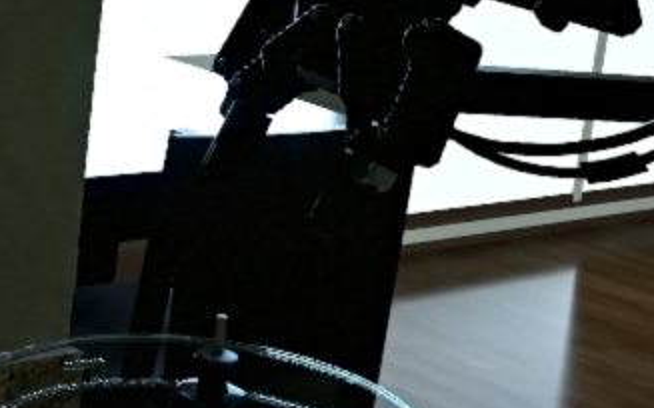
Operator: I need to know which is nearer the camera, point x=287, y=177 or point x=315, y=85.
Robot: Point x=315, y=85.
Operator: What's the distance from my viewpoint to point x=227, y=139?
Robot: Approx. 0.86 m.
Operator: How far does point x=149, y=301 lie from the point of view of this shot?
Robot: Approx. 2.39 m.
Operator: Guess how far point x=91, y=231 is from the lens.
Robot: Approx. 2.47 m.
Operator: point x=45, y=337 or point x=533, y=97 nearer to camera
Robot: Point x=45, y=337.
